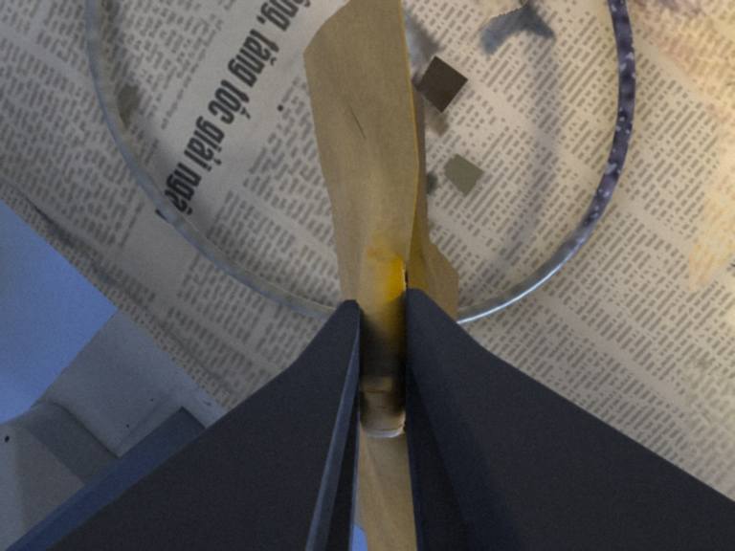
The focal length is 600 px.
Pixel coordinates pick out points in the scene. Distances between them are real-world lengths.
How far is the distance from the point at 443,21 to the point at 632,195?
0.378ft

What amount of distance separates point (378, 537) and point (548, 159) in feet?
0.62

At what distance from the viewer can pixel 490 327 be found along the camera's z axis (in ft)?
0.94

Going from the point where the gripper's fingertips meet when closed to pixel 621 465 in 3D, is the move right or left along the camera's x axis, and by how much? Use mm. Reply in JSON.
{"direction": "right", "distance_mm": 18}

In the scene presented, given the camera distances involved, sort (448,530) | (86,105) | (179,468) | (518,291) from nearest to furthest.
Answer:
(179,468) < (448,530) < (518,291) < (86,105)

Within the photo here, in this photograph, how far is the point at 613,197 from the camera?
27.2 cm

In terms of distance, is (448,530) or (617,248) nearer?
(448,530)

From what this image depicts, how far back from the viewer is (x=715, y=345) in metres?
0.27

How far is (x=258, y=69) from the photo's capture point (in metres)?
0.28

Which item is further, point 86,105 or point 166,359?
point 166,359

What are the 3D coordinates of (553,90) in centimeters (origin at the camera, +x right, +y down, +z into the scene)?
(8.4, -8.3, 27.1)

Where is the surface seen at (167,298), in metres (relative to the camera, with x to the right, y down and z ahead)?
(-0.105, 0.012, 0.316)

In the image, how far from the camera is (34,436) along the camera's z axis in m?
0.93

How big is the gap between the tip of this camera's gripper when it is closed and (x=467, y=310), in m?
0.16

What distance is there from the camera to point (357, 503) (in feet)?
1.04

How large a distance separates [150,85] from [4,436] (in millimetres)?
849

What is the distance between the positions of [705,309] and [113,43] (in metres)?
0.30

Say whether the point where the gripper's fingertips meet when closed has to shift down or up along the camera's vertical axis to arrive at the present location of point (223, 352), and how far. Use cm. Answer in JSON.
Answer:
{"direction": "down", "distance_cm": 3.1}

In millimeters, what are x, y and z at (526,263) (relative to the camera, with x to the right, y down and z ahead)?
(74, -6, 280)

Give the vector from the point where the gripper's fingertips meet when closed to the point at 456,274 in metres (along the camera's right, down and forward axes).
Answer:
(0.037, -0.010, 0.150)

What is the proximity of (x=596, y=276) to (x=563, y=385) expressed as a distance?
53mm

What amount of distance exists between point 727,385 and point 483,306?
0.386 feet

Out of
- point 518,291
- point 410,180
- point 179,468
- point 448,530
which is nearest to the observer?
point 179,468

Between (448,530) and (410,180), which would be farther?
(410,180)

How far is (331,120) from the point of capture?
0.16m

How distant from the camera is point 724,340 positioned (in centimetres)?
27.0

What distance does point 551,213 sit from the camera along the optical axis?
0.28 metres
